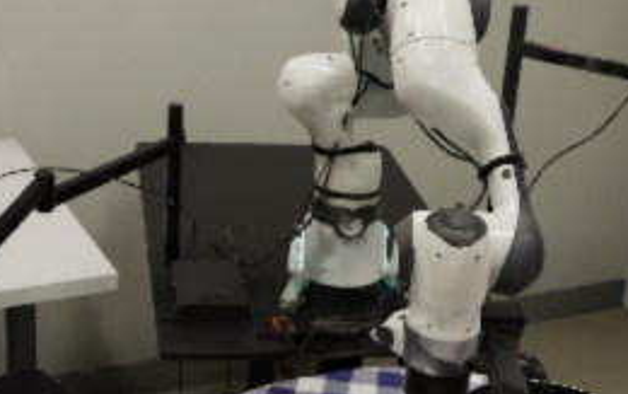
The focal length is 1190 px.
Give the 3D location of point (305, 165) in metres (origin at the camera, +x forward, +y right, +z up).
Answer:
(2.710, -0.019, 0.071)

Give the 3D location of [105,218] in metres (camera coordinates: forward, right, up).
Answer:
(2.923, -0.512, -0.053)

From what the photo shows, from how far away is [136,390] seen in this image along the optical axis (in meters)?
3.127

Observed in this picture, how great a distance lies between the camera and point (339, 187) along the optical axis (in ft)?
6.443

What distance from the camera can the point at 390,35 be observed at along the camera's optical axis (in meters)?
1.570

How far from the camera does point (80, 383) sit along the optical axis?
9.984ft

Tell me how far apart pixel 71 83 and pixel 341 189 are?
3.387ft

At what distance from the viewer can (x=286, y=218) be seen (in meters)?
2.409

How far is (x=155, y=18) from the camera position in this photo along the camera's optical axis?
9.176 feet

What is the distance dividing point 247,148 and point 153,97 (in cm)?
27.4

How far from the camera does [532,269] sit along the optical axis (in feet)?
4.604

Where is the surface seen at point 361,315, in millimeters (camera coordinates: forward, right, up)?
(2006, 80, -200)

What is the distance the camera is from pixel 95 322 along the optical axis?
9.890 feet

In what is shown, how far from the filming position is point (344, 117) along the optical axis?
1.913 metres

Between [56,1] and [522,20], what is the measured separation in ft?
3.862
